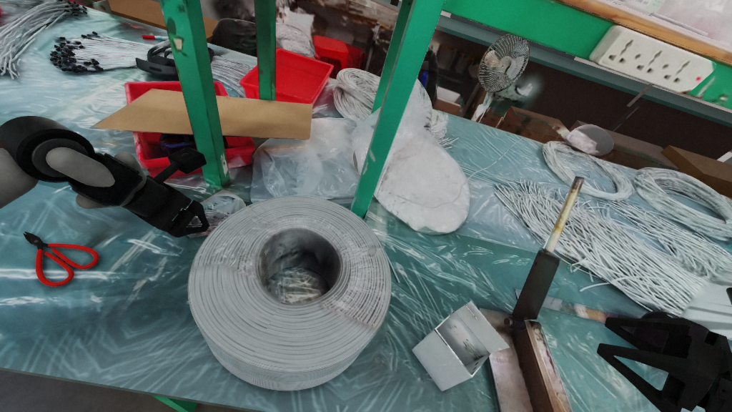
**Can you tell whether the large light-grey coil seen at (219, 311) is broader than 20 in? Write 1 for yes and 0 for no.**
0

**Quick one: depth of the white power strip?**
Its depth is about 16.6 in.

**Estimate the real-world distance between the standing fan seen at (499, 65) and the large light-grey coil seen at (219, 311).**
Looks like 78.5 in.

